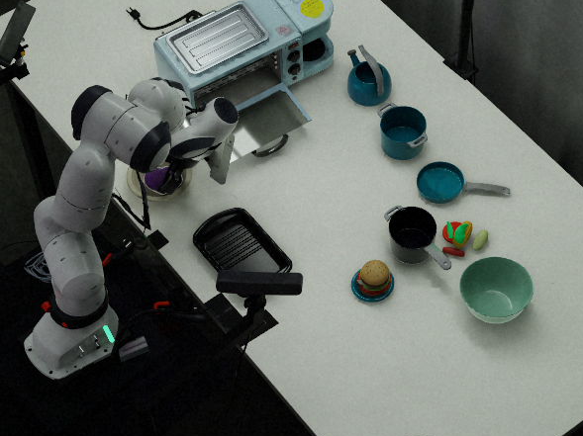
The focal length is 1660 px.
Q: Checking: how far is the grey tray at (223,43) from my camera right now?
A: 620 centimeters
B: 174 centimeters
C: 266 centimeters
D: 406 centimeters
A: D
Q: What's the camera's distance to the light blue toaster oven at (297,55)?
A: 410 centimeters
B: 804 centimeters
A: A
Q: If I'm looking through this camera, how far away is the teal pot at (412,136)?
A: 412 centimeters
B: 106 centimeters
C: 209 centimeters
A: A
